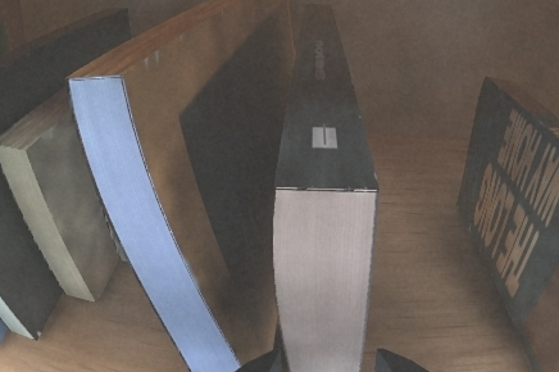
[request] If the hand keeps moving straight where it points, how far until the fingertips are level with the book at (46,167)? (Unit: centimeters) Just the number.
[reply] 5.0
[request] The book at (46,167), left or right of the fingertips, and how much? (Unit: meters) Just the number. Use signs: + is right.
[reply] -0.127
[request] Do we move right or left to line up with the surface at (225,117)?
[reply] left
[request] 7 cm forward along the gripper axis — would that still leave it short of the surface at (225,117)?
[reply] no
